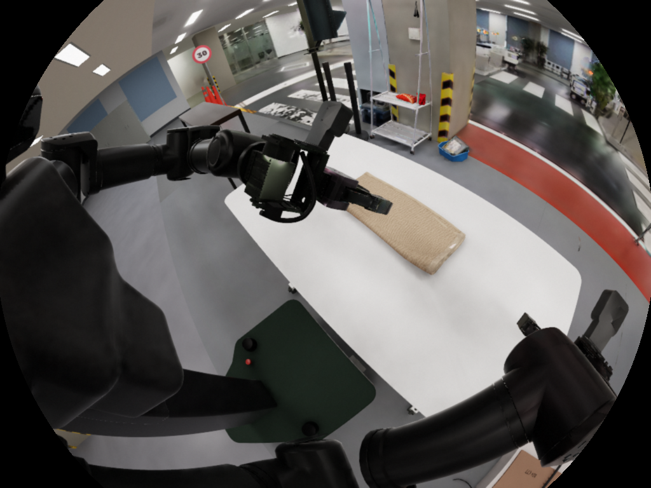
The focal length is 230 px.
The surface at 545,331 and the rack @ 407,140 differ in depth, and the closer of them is the surface at 545,331.
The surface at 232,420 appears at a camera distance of 0.546 metres.
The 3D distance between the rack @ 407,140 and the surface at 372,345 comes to 2.181 metres.
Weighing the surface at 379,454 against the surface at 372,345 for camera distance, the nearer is the surface at 379,454.
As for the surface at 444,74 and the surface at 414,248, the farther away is the surface at 444,74.
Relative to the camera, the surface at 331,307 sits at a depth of 0.518 metres.
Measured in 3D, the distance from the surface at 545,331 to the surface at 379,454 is 0.194 metres.
